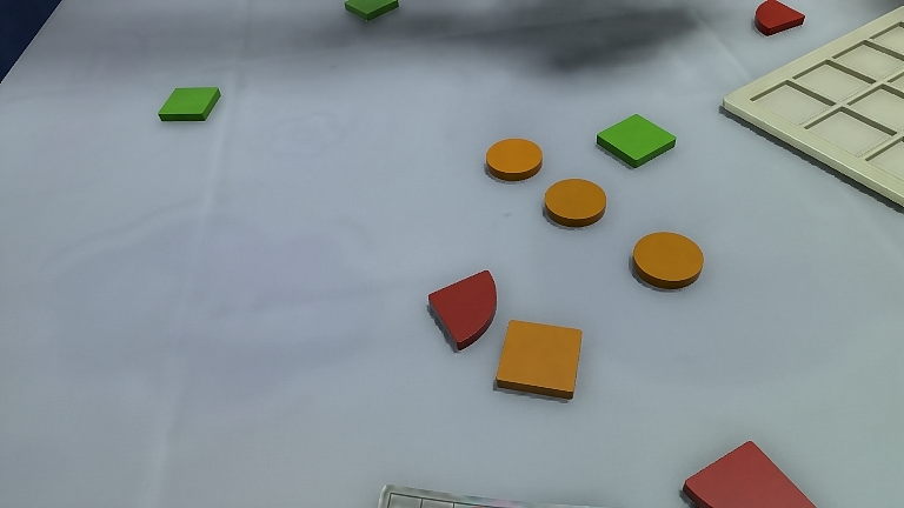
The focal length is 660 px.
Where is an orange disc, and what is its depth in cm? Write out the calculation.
Position in the image: (587, 209)
Edges: (543, 203), (606, 203)
Apparent span = 606 - 543 = 63 px
True span ≈ 2.6 cm
Distance = focal length · true span / apparent span = 660 · 2.6 / 63 = 27.2 cm
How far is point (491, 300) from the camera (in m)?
0.24
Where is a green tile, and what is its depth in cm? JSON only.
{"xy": [637, 151], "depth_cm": 29.2}
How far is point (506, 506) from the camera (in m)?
0.19
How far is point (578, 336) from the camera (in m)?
0.23
